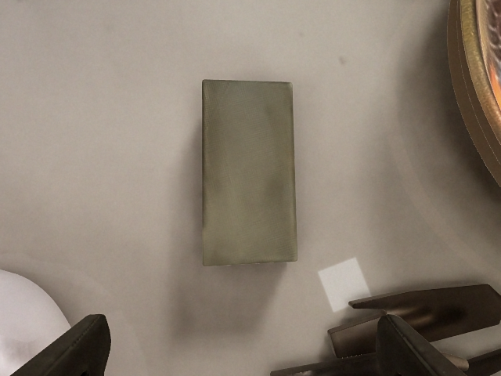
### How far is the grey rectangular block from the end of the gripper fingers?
101 millimetres.

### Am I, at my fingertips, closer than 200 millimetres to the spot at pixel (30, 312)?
Yes.

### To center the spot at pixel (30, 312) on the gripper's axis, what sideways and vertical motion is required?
Left by 114 millimetres, down by 52 millimetres.

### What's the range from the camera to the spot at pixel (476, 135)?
183 millimetres.

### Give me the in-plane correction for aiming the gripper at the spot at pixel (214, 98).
Left by 18 millimetres, up by 44 millimetres.

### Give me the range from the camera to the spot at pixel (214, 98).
181 millimetres.

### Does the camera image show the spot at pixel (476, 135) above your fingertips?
Yes.

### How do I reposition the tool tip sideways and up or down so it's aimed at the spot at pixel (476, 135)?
Right by 136 millimetres, up by 25 millimetres.

